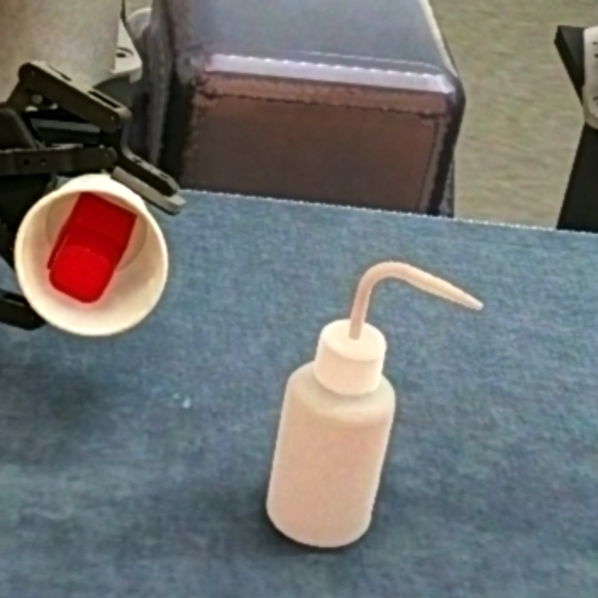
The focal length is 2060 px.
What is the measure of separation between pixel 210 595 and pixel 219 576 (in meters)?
0.015

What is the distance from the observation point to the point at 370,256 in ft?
4.114

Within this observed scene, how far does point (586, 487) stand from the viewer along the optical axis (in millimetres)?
1090

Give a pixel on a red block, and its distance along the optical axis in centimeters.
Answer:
[77,258], 101.5 centimeters

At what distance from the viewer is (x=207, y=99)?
1.391 metres

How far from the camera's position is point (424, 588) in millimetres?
997

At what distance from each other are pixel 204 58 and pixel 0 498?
0.473m

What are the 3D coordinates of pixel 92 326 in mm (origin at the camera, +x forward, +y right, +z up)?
(1012, -101, -13)

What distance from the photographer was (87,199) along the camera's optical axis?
1052 mm

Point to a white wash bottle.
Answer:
(353, 446)

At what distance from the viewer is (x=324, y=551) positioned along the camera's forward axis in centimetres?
100.9

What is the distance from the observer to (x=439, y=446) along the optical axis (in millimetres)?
1099

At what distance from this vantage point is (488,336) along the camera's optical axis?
120.0cm

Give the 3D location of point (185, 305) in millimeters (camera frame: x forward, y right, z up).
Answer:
(1174, -65, -4)
